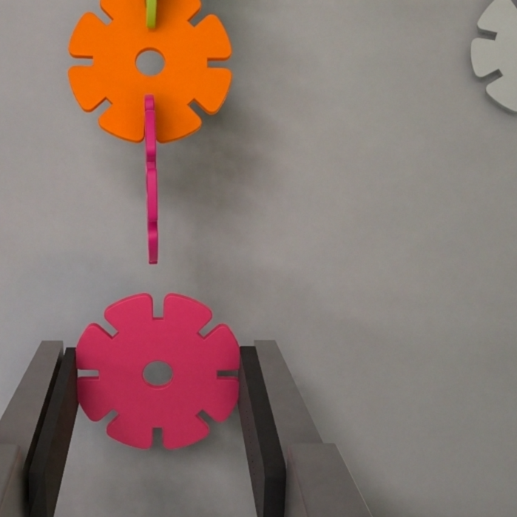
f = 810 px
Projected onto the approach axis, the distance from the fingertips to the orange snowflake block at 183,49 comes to 0.9 inches.
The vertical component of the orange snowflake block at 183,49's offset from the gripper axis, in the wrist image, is 2.3 inches up.
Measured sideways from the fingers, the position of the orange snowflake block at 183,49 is 0.2 inches to the right.
